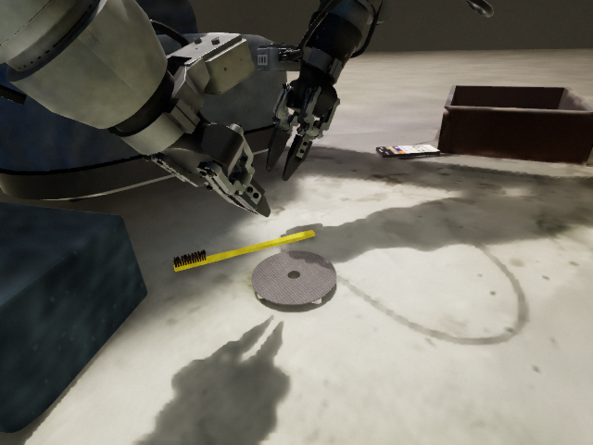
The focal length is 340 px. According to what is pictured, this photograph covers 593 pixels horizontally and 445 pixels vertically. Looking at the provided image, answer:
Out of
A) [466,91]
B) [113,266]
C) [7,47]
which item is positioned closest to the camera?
[7,47]

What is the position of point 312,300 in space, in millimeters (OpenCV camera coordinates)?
(18, 87, 379)

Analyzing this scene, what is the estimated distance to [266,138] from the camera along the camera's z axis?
0.699m

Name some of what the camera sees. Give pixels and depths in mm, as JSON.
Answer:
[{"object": "yellow brush", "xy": [272, 243], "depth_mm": 492}, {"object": "smartphone", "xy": [384, 150], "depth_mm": 831}, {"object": "dark brown box", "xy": [488, 111], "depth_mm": 743}, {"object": "grey grinding disc", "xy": [264, 280], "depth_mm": 414}]

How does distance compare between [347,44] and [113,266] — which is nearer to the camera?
[113,266]

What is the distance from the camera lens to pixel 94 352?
1.095 feet

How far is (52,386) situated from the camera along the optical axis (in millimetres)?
289

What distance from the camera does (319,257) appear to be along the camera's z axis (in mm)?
451

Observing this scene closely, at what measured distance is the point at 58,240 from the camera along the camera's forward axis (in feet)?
1.046

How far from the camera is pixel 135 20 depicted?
17.1 cm

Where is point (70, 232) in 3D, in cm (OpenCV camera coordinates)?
(-22.0, 0.9, 33.2)

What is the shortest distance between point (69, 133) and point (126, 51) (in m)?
0.409

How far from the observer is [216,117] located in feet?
2.027

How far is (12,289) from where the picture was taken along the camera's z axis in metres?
0.258

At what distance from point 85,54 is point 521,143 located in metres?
0.837

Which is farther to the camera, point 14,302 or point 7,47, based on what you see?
point 14,302

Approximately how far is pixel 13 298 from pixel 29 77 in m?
0.179

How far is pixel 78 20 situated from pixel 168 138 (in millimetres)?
73
